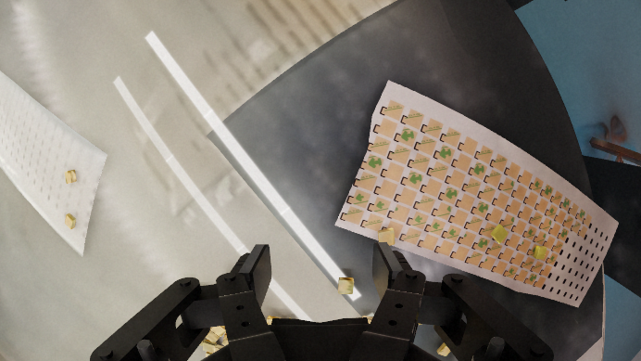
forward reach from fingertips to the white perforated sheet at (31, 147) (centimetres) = 3.5
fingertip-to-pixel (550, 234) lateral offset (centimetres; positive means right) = +19.6
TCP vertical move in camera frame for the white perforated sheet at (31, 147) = up
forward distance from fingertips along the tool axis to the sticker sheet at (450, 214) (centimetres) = 3.7
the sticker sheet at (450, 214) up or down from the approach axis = up
